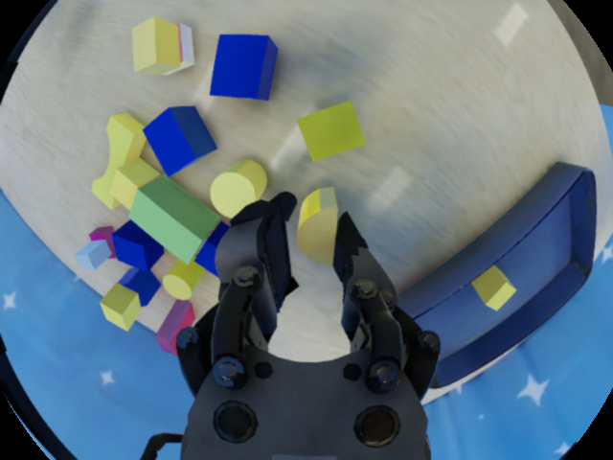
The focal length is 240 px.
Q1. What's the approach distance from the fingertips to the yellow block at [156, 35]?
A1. 2.8 centimeters

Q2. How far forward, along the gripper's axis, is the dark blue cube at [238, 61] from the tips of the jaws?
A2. 3.1 centimeters

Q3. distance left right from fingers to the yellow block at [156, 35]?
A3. 8.6 centimeters left

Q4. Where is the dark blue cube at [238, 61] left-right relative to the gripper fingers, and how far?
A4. 4.1 centimeters left

